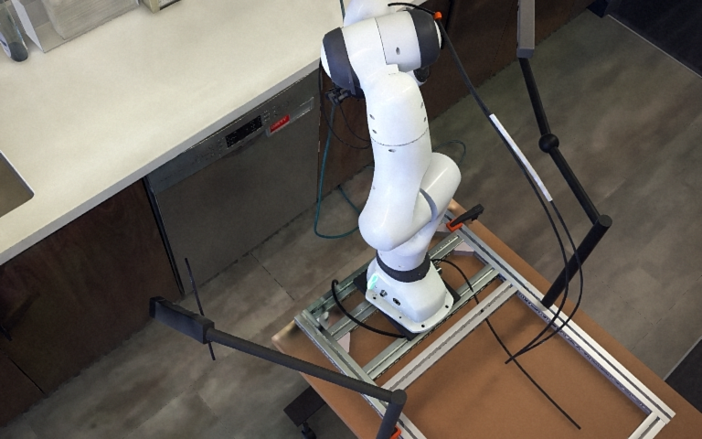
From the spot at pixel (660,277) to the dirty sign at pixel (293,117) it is 5 ft.
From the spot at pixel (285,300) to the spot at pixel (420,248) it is 4 ft.
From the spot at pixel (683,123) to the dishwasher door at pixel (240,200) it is 7 ft.
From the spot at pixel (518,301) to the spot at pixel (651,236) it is 4 ft.
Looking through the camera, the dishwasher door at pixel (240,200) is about 7 ft away.
